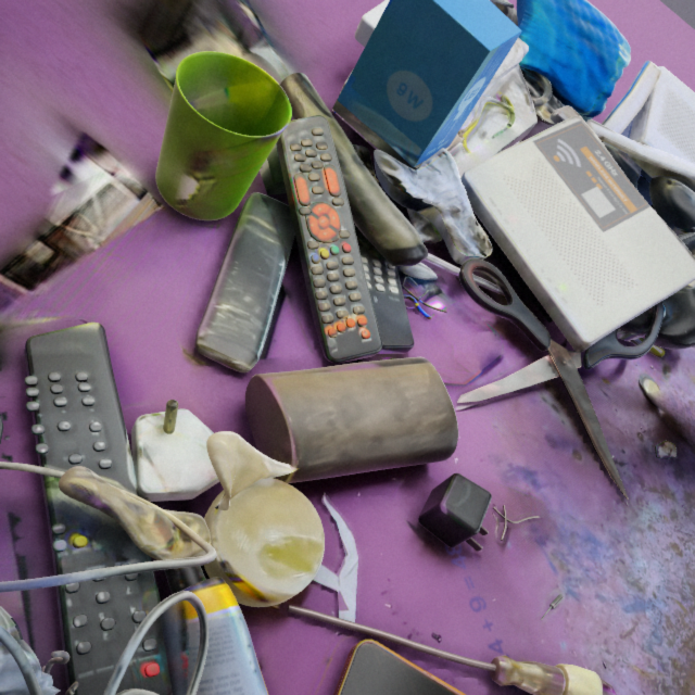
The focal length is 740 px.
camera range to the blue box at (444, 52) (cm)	52.4
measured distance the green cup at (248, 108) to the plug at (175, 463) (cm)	25.3
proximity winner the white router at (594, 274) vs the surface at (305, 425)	surface at (305, 425)
